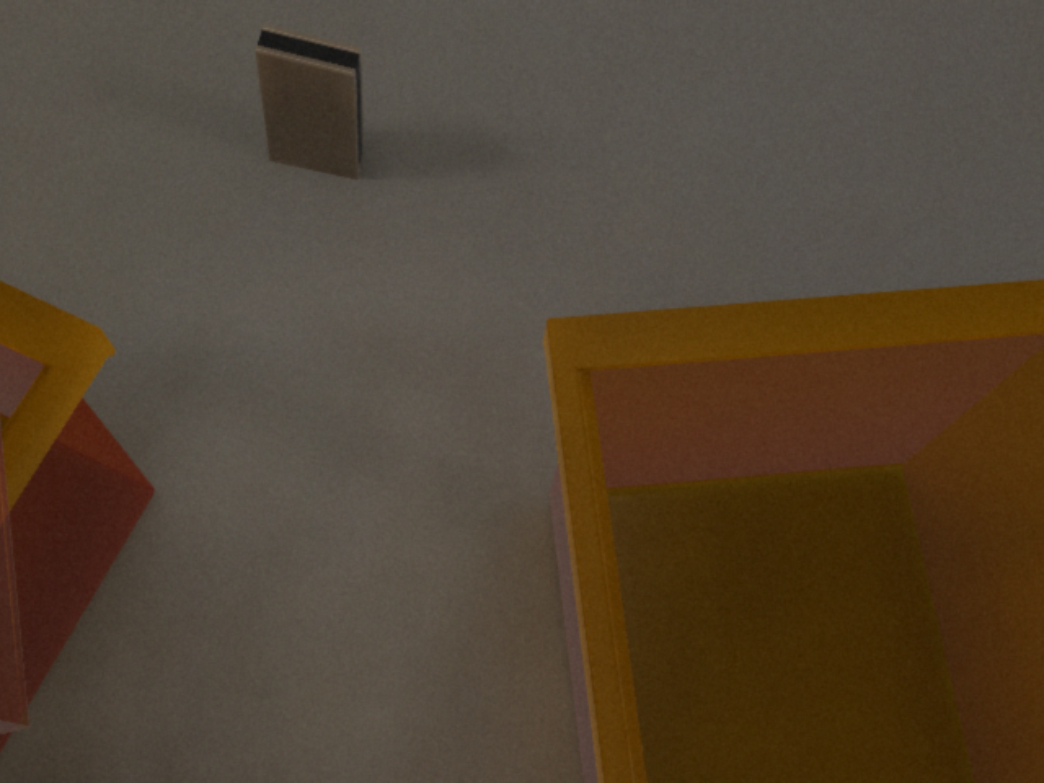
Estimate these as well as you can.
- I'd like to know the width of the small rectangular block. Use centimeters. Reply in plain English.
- The real width of the small rectangular block is roughly 3.8 cm.
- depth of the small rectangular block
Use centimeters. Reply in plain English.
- The photo places the small rectangular block at a depth of 41.3 cm.
